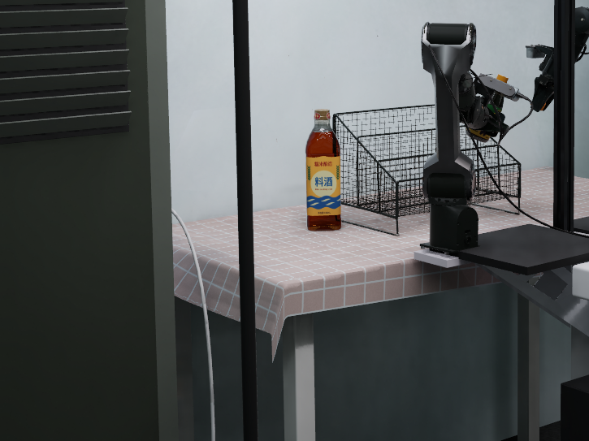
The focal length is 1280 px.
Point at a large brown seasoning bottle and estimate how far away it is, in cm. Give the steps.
Pixel: (326, 141)
Edges: (322, 120), (323, 230)
Apparent size = √((323 − 322)² + (230 − 120)²) = 110 px
Actual size ≈ 23.6 cm
Distance from the camera = focal length × actual size ÷ apparent size = 1280 × 23.6 ÷ 110 = 274.6 cm
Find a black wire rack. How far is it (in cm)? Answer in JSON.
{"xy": [379, 201], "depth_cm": 272.0}
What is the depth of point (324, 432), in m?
3.146
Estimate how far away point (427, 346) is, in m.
3.344
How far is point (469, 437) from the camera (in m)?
3.472
